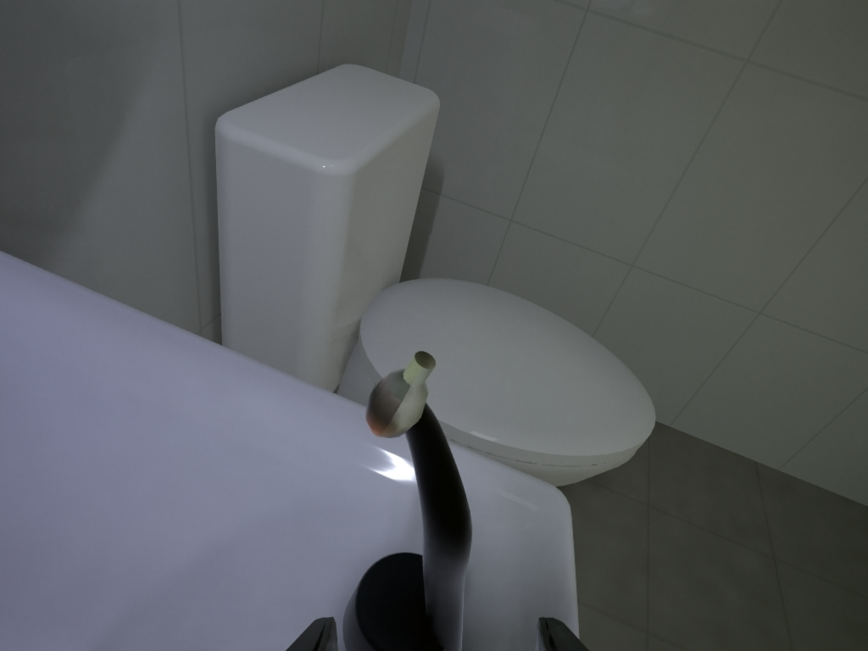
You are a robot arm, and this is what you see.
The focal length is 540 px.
Aligning the TCP with the point at [30, 410] requires a shift to the left.
In the photo, the point at [245, 493] is found to the left of the gripper.
Relative to the camera, the black curved handle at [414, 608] sits at a depth of 196 millimeters.
The gap from the gripper tips to the point at [429, 584] is around 81 millimeters.
